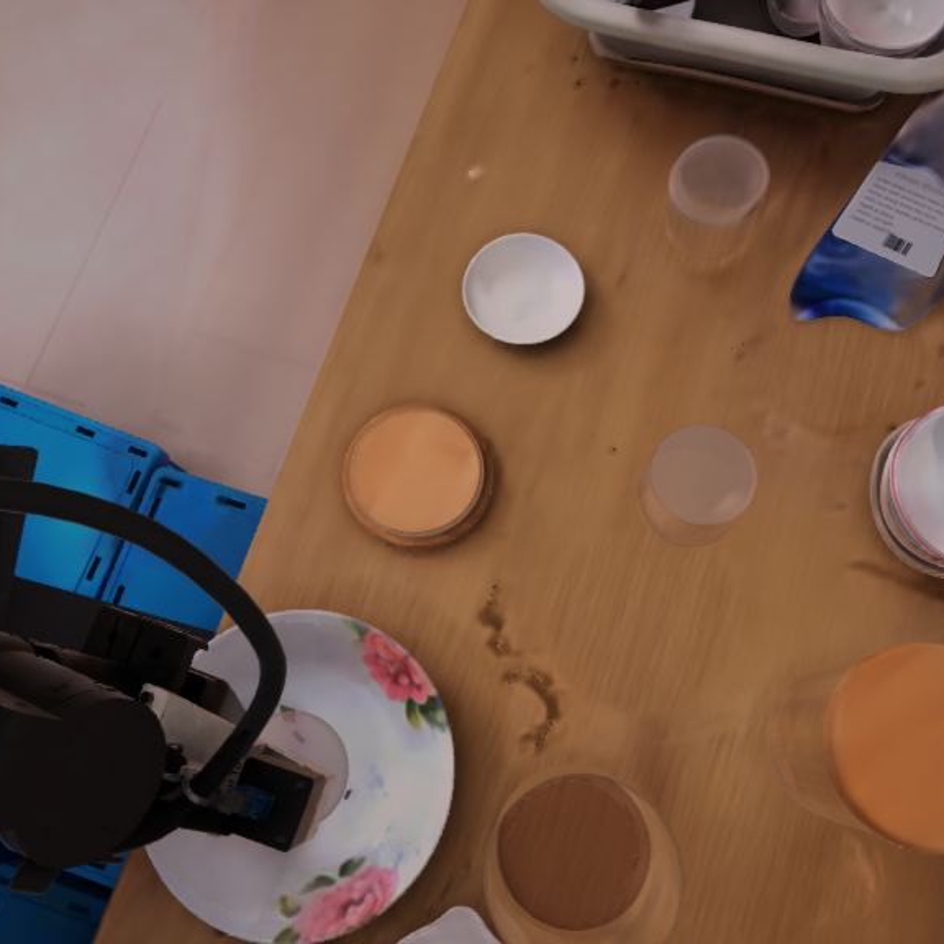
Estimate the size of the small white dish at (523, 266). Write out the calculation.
Physical size ≈ 8.8 cm
Edge pixels: (462, 288), (585, 288)
Apparent size = 585 - 462 = 123 px
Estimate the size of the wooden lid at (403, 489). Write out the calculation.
Physical size ≈ 10.4 cm
Edge pixels: (367, 527), (471, 422)
Apparent size = sqrt((471 - 367)^2 + (527 - 422)^2) = 148 px
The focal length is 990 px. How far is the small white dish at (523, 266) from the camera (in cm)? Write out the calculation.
Depth = focal length * physical size / apparent size = 990 * 8.8 / 123 = 70.8 cm
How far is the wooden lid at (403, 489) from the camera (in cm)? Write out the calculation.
Depth = focal length * physical size / apparent size = 990 * 10.4 / 148 = 69.6 cm
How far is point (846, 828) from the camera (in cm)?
63.5
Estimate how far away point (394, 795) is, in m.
0.635
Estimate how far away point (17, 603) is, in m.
0.742
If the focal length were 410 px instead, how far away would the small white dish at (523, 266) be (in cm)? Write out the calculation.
Depth = focal length * physical size / apparent size = 410 * 8.8 / 123 = 29.3 cm
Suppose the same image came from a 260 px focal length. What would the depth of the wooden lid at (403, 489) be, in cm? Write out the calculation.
Depth = focal length * physical size / apparent size = 260 * 10.4 / 148 = 18.3 cm
